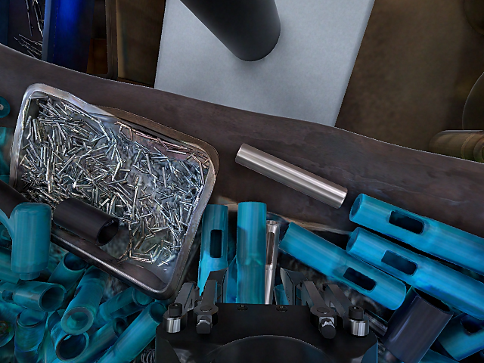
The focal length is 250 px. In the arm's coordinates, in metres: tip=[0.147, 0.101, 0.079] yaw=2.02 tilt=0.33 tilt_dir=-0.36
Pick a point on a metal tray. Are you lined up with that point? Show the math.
Metal tray: at (149, 282)
Going straight down, the gripper lands at: (257, 262)
Offset right in the image ~ -0.126 m
Offset up in the image ~ -0.049 m
Image right, in the arm's axes = (cos(yaw), sin(yaw)) = (cos(2.02), sin(2.02)) = (-0.434, 0.901)
Image up, in the arm's axes = (-sin(yaw), cos(yaw)) = (-0.901, -0.434)
Move = offset right * image right + offset up * image up = -0.126 * (-0.434, 0.901) + (-0.049) * (-0.901, -0.434) = (0.099, -0.092) m
New position = tip + move = (0.147, 0.101) + (0.099, -0.092) = (0.246, 0.009) m
Length of the move = sqrt(0.099**2 + (-0.092)**2) = 0.135 m
Lined up (within 0.02 m)? 0.135 >= 0.02, so no
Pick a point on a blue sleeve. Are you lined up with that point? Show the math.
Blue sleeve: at (386, 283)
Going straight down, the gripper lands at: (257, 262)
Offset right in the image ~ 0.114 m
Offset up in the image ~ -0.014 m
Image right, in the arm's axes = (cos(yaw), sin(yaw)) = (cos(2.02), sin(2.02)) = (-0.434, 0.901)
Image up, in the arm's axes = (-sin(yaw), cos(yaw)) = (-0.901, -0.434)
Move = offset right * image right + offset up * image up = 0.114 * (-0.434, 0.901) + (-0.014) * (-0.901, -0.434) = (-0.037, 0.109) m
New position = tip + move = (0.147, 0.101) + (-0.037, 0.109) = (0.110, 0.210) m
Length of the move = sqrt((-0.037)**2 + 0.109**2) = 0.115 m
Lined up (within 0.02 m)? 0.115 >= 0.02, so no
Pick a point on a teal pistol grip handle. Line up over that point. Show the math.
Teal pistol grip handle: at (31, 247)
Going straight down, the gripper lands at: (257, 262)
Offset right in the image ~ -0.251 m
Offset up in the image ~ -0.010 m, ignoring height (the point only appears above the landing spot because of the viewpoint)
Image right, in the arm's axes = (cos(yaw), sin(yaw)) = (cos(2.02), sin(2.02)) = (-0.434, 0.901)
Image up, in the arm's axes = (-sin(yaw), cos(yaw)) = (-0.901, -0.434)
Move = offset right * image right + offset up * image up = -0.251 * (-0.434, 0.901) + (-0.010) * (-0.901, -0.434) = (0.118, -0.222) m
New position = tip + move = (0.147, 0.101) + (0.118, -0.222) = (0.265, -0.121) m
Length of the move = sqrt(0.118**2 + (-0.222)**2) = 0.251 m
Lined up before moving (within 0.02 m)? 0.251 >= 0.02, so no
